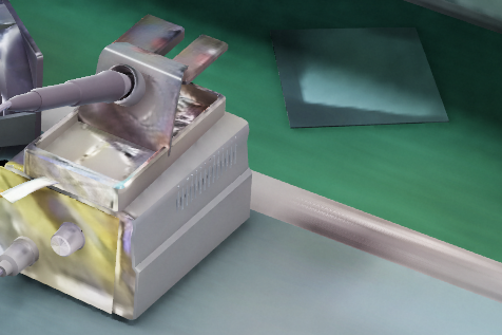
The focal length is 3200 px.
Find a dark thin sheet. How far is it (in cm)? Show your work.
Pixel: (372, 67)
Opposite edges: (280, 79), (432, 73)
Size in pixels = sqrt((432 - 280)^2 + (79 - 73)^2) = 152 px
Real size ≈ 12.0 cm
Depth = focal length * real size / size in pixels = 3200 * 12.0 / 152 = 252.6 cm
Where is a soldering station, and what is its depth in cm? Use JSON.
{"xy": [117, 244], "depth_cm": 217.3}
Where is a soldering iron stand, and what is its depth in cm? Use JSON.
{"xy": [123, 136], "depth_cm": 220.8}
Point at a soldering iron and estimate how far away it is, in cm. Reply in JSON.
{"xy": [74, 91], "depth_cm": 211.9}
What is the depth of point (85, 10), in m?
2.53
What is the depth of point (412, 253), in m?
2.29
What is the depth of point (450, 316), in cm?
223.9
